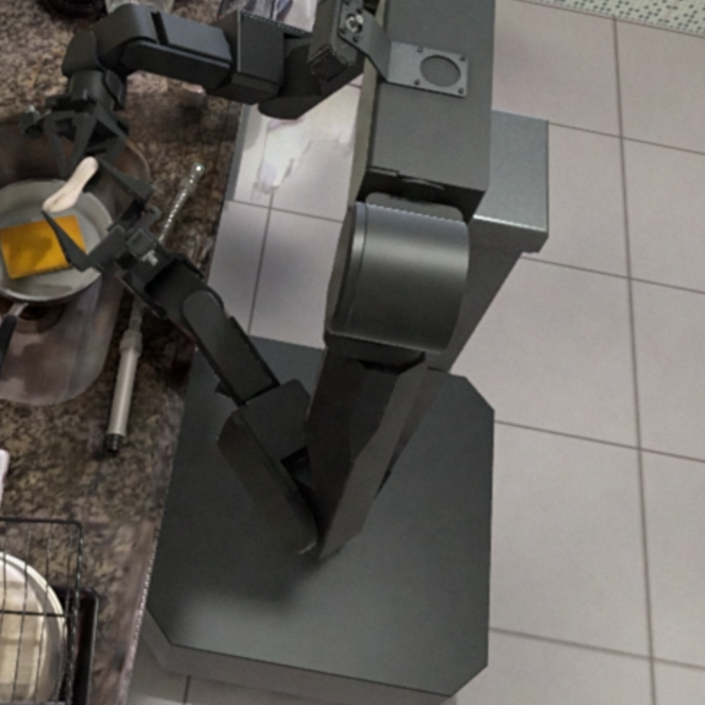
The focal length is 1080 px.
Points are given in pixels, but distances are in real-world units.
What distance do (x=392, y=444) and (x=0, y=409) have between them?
49.4cm

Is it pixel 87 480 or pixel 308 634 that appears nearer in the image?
pixel 87 480

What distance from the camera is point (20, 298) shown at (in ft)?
4.882

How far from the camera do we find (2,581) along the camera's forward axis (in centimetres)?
107.5

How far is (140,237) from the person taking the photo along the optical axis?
3.978 ft

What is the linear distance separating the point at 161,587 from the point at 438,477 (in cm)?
55.6

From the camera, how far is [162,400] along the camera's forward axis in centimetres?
135.0

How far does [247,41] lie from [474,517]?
106.1 centimetres

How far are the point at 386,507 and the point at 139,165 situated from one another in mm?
843

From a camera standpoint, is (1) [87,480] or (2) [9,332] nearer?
(1) [87,480]

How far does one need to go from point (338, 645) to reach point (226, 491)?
1.075 feet

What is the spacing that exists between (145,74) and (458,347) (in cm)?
63.9

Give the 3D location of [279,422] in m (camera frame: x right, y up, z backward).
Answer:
(-0.083, -0.077, -1.235)

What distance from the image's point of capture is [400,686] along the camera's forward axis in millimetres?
1929

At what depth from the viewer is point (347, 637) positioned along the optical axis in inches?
76.59

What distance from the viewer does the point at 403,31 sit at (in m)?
1.044

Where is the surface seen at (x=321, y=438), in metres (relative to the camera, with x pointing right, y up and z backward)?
(-0.033, -0.086, -1.128)

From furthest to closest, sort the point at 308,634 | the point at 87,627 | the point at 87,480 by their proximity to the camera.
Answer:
the point at 308,634 > the point at 87,480 > the point at 87,627

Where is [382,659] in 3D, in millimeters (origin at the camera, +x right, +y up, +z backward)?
(46, -518, -1942)

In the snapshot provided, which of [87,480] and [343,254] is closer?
[343,254]

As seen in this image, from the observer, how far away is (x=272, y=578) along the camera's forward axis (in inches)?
77.27

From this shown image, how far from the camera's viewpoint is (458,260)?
0.933 meters

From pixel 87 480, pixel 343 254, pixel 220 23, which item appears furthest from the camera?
pixel 220 23
